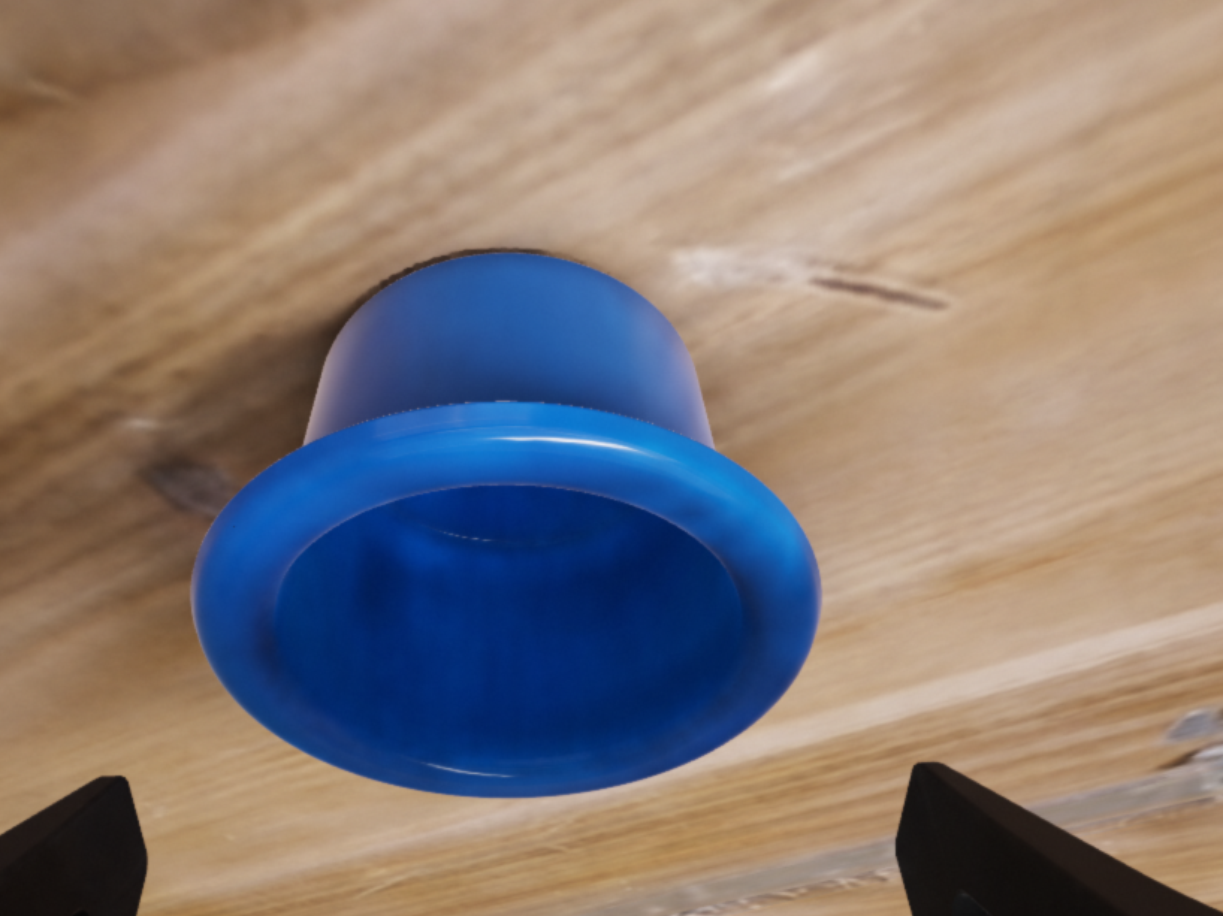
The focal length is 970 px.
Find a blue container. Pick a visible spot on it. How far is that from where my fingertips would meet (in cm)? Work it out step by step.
Where the fingertips would meet: at (523, 809), depth: about 11.4 cm
Blue container: at (540, 598), depth: about 16.4 cm
Ahead = object depth - fingertip depth = 16.4 - 11.4 = 5.0 cm
Right of the fingertips: about 0.2 cm
Down from the fingertips: about -2.3 cm
Distance = sqrt(ahead^2 + right^2 + down^2) = sqrt(5.0^2 + 0.2^2 + (-2.3)^2) = 5.5 cm
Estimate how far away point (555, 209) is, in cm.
12.9
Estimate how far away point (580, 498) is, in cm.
16.4
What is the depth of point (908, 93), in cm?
11.8
